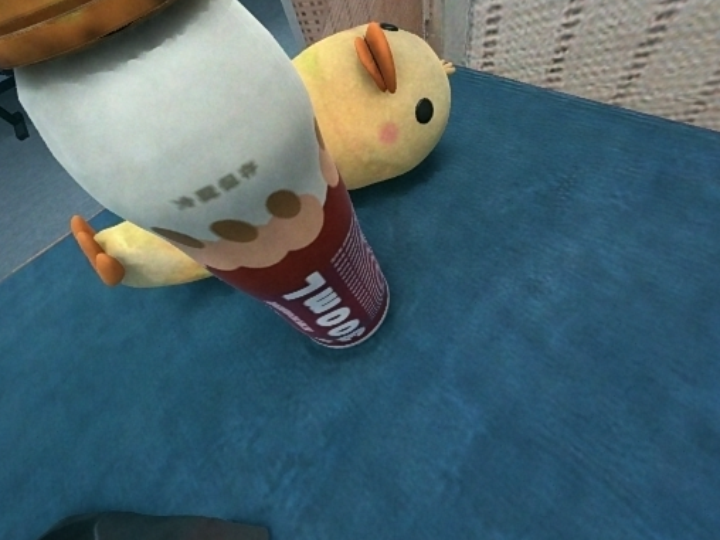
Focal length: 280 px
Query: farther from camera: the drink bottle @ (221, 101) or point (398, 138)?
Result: point (398, 138)
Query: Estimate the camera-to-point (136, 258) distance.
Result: 14 centimeters
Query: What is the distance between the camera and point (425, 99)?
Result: 14 centimeters
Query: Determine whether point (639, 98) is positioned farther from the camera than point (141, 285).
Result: yes
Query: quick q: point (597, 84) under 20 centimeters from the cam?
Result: no
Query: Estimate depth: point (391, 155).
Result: 16 centimeters
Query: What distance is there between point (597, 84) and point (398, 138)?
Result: 27 centimeters
